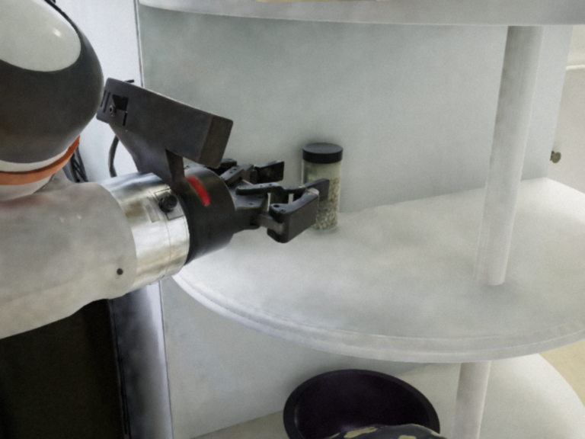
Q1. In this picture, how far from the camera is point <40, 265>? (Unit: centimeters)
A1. About 37.5cm.

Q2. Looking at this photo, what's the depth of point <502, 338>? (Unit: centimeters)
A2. About 49.1cm.

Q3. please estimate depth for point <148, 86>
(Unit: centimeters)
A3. About 58.0cm.

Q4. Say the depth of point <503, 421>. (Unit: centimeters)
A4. About 78.5cm.

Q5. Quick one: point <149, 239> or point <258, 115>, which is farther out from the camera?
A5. Point <258, 115>.

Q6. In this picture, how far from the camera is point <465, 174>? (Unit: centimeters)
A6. About 79.2cm.

